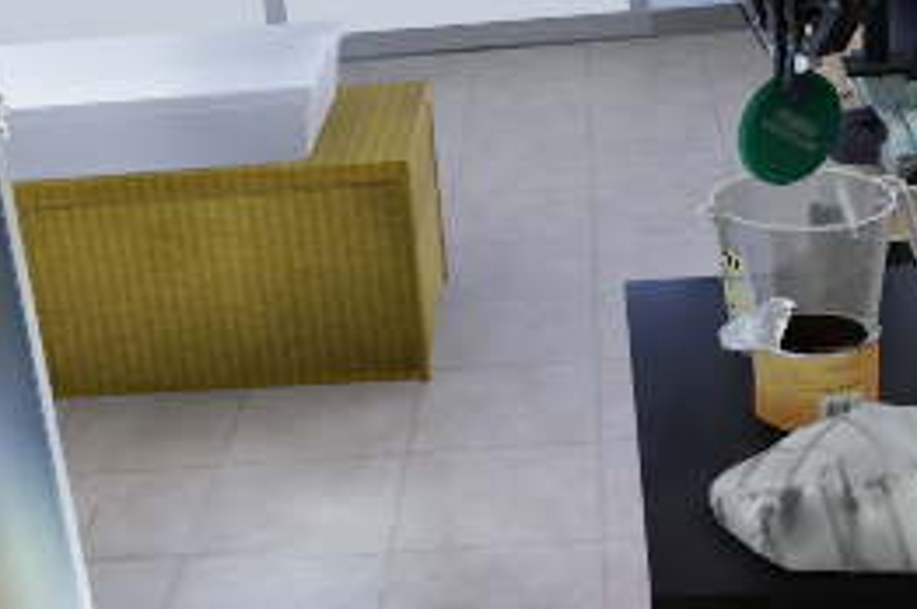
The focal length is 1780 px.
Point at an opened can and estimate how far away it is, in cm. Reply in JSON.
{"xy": [785, 393], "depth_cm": 121.9}
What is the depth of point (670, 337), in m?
1.399
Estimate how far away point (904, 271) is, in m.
1.473
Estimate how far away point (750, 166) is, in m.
1.300
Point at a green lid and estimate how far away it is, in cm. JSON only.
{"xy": [778, 159], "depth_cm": 130.9}
